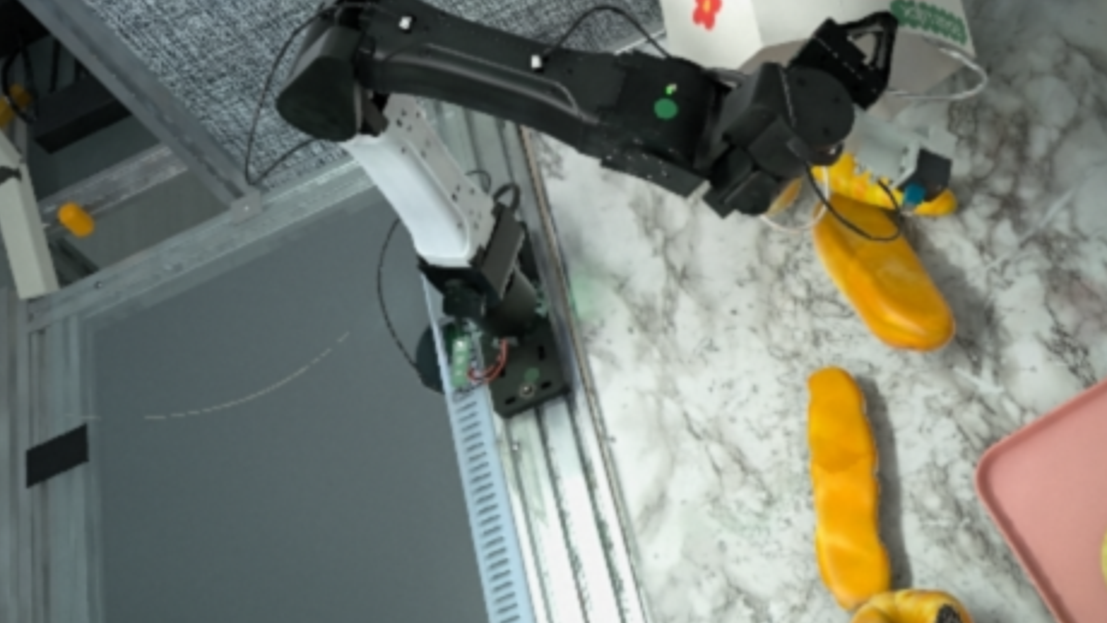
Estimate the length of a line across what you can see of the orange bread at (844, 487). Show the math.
Physical size ≈ 5.1 cm
Endpoints: (813, 491), (877, 484)
Apparent size = √((877 − 813)² + (491 − 484)²) = 64 px
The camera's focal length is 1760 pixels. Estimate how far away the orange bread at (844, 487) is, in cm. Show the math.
Depth = focal length × physical size ÷ apparent size = 1760 × 5.1 ÷ 64 = 140.2 cm
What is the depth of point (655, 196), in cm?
162.9
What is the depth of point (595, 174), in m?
1.672
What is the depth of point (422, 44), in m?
1.216
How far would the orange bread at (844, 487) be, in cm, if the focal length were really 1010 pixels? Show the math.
Depth = focal length × physical size ÷ apparent size = 1010 × 5.1 ÷ 64 = 80.5 cm
